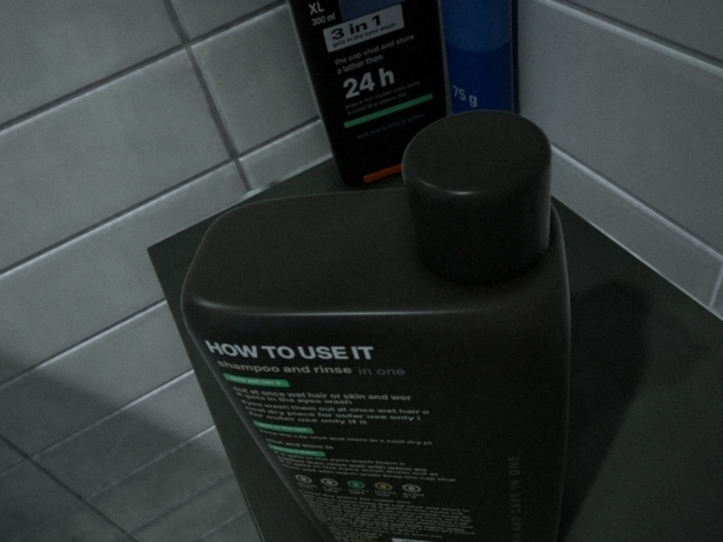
how far apart the point at x=620, y=118 and the dark bottle near x=383, y=447
In cm, please. Round it. Answer in JSON.
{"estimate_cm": 18}
how far apart the point at x=537, y=394 and the point at x=358, y=196
In cm, please. Round it. Answer in JSON.
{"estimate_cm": 6}
how far apart the point at x=320, y=63 and the point at x=5, y=526
In cm, please. Round it. Answer in JSON.
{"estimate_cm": 42}
how far apart the point at x=318, y=372 and the point at x=76, y=225
In cm, please. Round it. Answer in JSON.
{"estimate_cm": 27}
Depth check: is the point at x=620, y=118 in front of the dark bottle near x=383, y=447 from the camera's point of view? Answer in JSON.
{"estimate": false}
What's the camera's distance to the point at x=537, y=394, in cm? Round it. Answer in JSON.
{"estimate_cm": 12}
